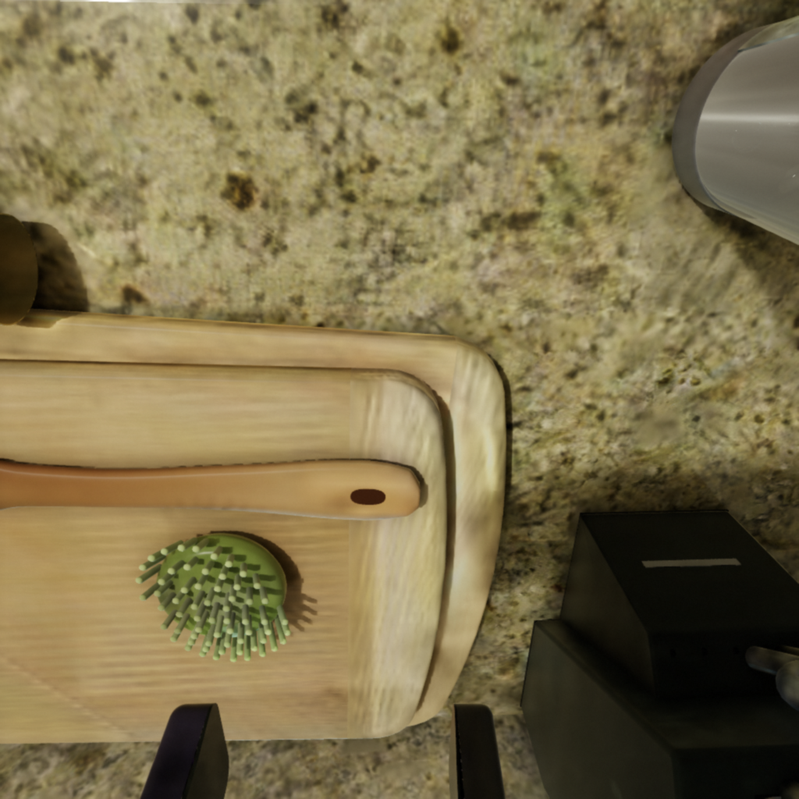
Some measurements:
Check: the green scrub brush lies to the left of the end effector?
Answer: yes
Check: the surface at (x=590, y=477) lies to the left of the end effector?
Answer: no
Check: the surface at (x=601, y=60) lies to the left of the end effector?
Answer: no
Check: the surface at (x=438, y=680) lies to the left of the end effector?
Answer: no
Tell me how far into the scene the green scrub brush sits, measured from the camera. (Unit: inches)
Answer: 11.1 inches
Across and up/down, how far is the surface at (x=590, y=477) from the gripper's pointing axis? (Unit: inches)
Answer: right by 5.1 inches, down by 3.5 inches
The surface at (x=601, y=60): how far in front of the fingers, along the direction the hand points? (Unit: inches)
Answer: 8.2 inches
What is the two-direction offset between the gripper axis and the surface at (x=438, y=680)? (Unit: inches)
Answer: right by 1.6 inches, down by 10.0 inches
